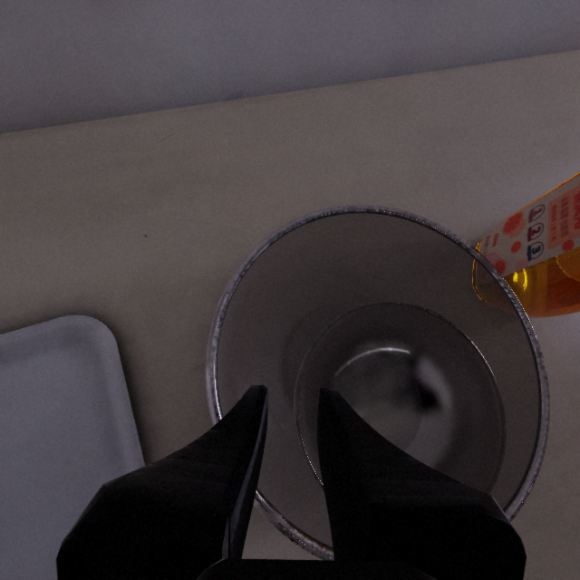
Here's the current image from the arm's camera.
To be level with the surface at (242, 239), the gripper must still advance 7.3 in.
To be level with the surface at (548, 497), the gripper must still advance 4.6 in.
To be level with the surface at (67, 141), the gripper must still advance 8.0 in.
